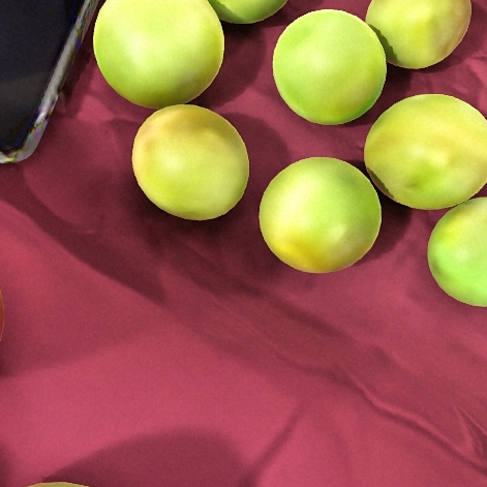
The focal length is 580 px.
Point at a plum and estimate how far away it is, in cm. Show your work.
Location: (343, 59)
Endpoints: (329, 9), (329, 124)
Apparent span = 124 − 9 = 115 px
Real span ≈ 3.4 cm
Depth = focal length × real span / apparent span = 580 × 3.4 / 115 = 17.1 cm
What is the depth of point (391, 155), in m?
0.16
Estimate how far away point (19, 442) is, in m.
0.11
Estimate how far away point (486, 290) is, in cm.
15.9
